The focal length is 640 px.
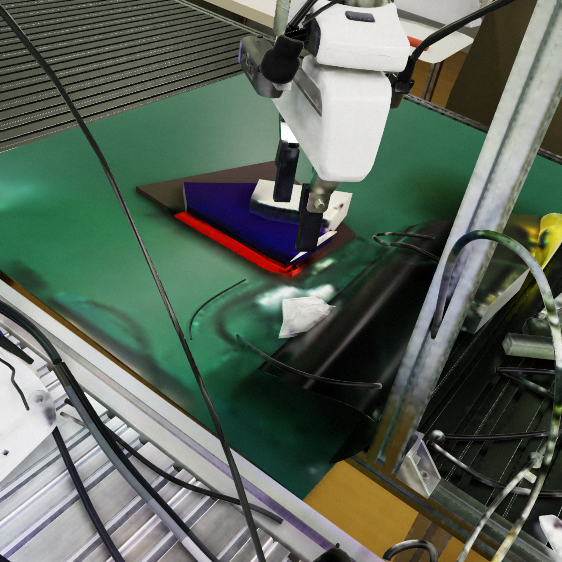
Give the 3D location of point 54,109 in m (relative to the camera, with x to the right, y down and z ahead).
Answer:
(-0.386, -0.292, 1.089)

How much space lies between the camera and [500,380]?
0.745m

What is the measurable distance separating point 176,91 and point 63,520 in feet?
3.045

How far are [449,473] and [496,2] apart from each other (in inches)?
16.77

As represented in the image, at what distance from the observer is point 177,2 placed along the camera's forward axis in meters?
1.680

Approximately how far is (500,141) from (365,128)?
91mm

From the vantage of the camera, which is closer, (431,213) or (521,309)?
(521,309)

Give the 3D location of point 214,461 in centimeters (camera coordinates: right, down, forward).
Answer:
(-5.7, 15.7, 55.5)

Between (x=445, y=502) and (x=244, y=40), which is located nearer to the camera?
(x=244, y=40)

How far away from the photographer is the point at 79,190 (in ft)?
2.961

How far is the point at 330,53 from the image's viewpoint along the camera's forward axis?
1.382ft

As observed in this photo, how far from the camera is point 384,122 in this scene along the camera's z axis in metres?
0.448

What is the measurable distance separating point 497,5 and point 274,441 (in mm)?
418

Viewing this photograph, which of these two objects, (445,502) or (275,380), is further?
(275,380)

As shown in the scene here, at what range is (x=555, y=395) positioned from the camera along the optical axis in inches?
19.05

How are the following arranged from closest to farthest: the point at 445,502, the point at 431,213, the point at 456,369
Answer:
the point at 445,502, the point at 456,369, the point at 431,213

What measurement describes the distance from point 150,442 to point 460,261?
30.1 centimetres

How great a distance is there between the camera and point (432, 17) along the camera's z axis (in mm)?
1823

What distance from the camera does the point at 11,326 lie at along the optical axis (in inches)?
24.55

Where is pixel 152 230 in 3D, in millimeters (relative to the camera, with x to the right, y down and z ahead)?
(-173, -67, 856)

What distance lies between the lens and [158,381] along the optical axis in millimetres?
653

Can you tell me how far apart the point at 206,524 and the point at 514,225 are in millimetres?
665

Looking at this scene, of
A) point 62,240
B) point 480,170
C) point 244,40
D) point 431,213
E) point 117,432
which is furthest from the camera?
point 431,213
